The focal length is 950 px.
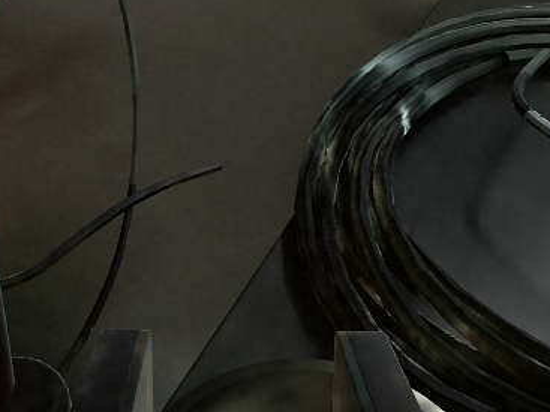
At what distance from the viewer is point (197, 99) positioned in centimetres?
165.0

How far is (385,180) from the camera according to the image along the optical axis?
29.6cm

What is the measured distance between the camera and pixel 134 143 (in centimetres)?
36.8

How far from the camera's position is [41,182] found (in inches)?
57.83

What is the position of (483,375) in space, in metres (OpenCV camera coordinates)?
(0.050, 0.040, 0.232)

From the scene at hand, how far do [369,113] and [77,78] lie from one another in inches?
56.71

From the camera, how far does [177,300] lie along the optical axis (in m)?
1.28

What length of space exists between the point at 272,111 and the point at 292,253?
4.412ft

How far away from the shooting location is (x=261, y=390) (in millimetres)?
169

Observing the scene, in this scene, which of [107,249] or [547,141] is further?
[107,249]

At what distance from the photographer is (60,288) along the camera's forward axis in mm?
1296

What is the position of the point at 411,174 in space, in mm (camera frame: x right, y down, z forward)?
(46, -11, 323)

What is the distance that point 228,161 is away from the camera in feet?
4.98

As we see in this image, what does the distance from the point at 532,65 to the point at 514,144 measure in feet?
0.10

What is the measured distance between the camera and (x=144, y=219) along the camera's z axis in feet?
4.62

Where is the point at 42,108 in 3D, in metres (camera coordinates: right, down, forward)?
(-0.402, -0.169, 1.621)

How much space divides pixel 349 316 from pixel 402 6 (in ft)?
5.69

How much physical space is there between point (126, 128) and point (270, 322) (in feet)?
4.41

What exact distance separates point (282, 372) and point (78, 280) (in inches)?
46.25
